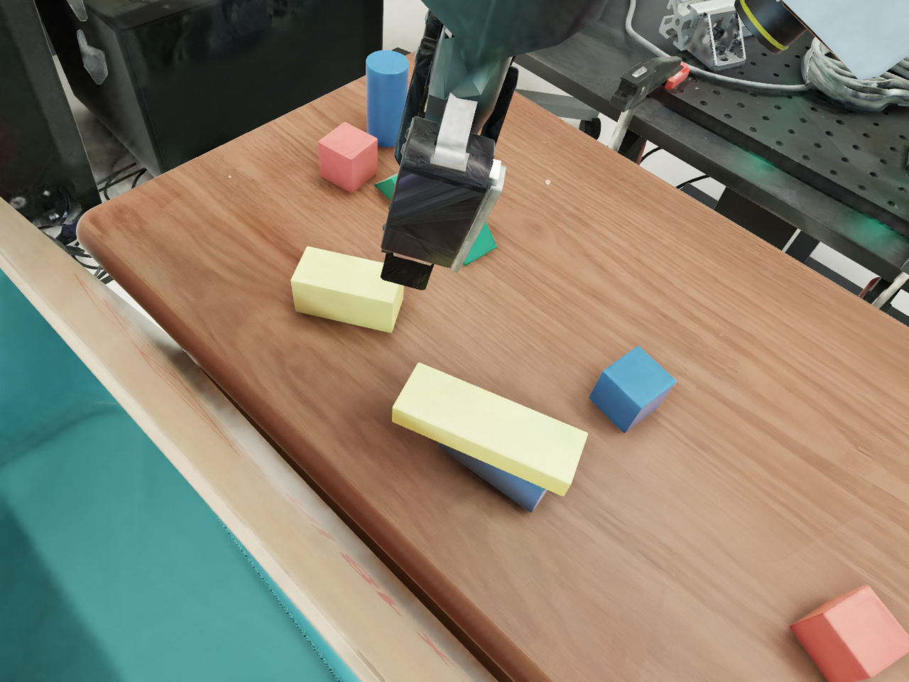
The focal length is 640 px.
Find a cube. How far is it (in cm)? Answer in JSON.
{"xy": [852, 619], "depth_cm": 28.0}
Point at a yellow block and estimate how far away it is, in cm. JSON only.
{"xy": [324, 283], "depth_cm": 36.2}
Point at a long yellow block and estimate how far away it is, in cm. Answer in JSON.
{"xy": [525, 443], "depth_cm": 29.8}
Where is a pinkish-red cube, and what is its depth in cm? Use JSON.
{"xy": [356, 155], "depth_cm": 42.8}
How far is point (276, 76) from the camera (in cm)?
141.7
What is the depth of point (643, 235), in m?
0.454
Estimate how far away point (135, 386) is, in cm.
19.8
